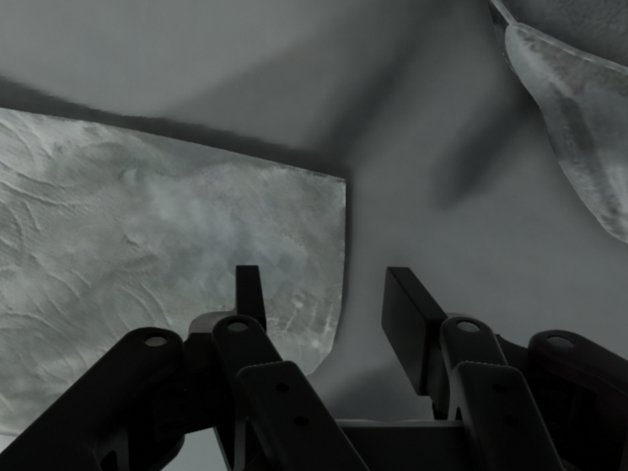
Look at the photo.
gripper advance to level with pixel <340, 382> (mm): 30
pixel <523, 191> left or right of hand: right
pixel <556, 275> side-to-side offset from the fingertips (mm; use signs: + is right): +90
alignment offset from the tool axis to pixel <340, 382> (mm; positive means right and down): +15, +53
